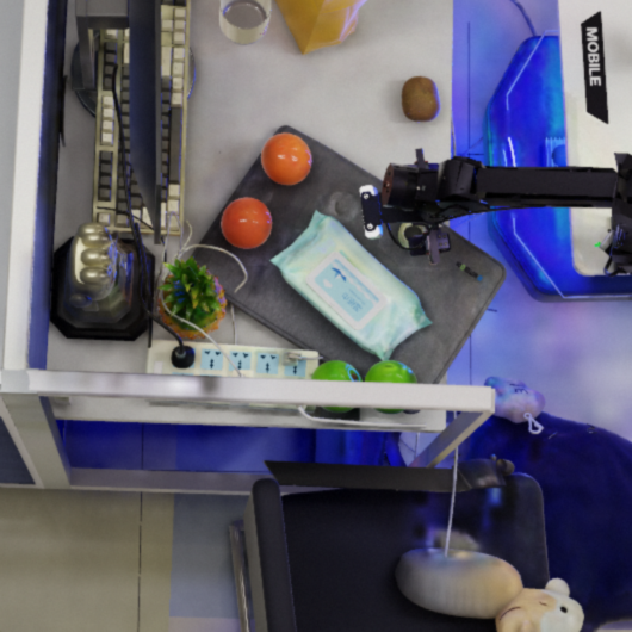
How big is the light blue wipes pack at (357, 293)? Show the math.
True span: about 22.0 cm
Endpoints: (298, 238), (405, 338)
Span in the image = sqrt((405 - 298)^2 + (338 - 238)^2) = 146 px
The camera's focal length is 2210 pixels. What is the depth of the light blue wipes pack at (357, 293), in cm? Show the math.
Depth = focal length * true span / span in the image = 2210 * 22.0 / 146 = 333.0 cm
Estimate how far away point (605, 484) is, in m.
3.903
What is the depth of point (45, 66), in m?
2.943
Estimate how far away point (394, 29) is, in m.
3.443
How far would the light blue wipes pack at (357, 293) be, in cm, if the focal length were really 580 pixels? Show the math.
Depth = focal length * true span / span in the image = 580 * 22.0 / 146 = 87.4 cm
